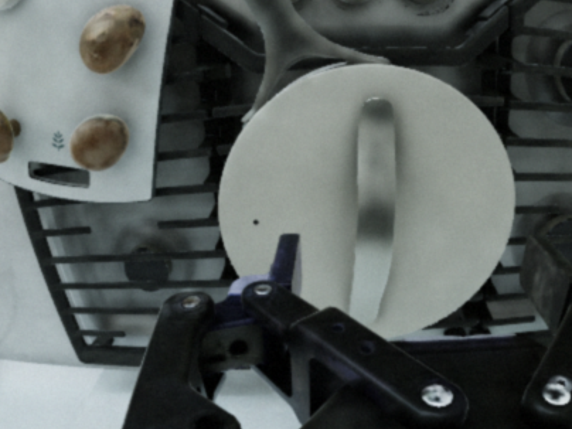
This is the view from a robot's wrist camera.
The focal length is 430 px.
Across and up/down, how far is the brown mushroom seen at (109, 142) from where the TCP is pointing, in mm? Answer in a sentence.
Getting the TCP in line with the brown mushroom seen at (109, 142) takes 215 mm left and 8 mm up.

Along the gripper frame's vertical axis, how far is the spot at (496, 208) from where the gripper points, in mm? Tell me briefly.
Move 26 mm down.

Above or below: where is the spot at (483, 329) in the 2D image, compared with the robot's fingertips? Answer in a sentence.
The spot at (483, 329) appears below the robot's fingertips in the 2D image.

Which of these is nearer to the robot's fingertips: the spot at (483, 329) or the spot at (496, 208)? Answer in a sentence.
Of the spot at (483, 329) and the spot at (496, 208), the fingers are closer to the spot at (496, 208).

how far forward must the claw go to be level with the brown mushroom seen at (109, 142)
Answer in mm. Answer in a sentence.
The approach depth from the fingertips to the brown mushroom seen at (109, 142) is about 169 mm.

